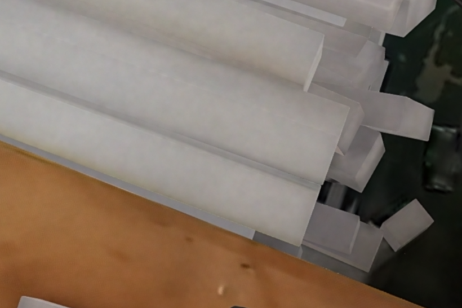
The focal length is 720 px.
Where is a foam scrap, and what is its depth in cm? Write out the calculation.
Pixel: (406, 217)
Endpoints: (396, 212), (415, 237)
Span in the image = sqrt((415 - 396)**2 + (237 - 212)**2) = 31 px
Actual span ~ 5.3 cm
Depth = focal length * actual span / span in the image = 720 * 5.3 / 31 = 123.1 cm
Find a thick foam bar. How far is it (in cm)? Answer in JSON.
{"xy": [189, 102], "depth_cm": 68.7}
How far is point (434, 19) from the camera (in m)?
1.374
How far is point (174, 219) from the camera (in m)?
0.654
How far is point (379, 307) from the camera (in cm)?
61.3
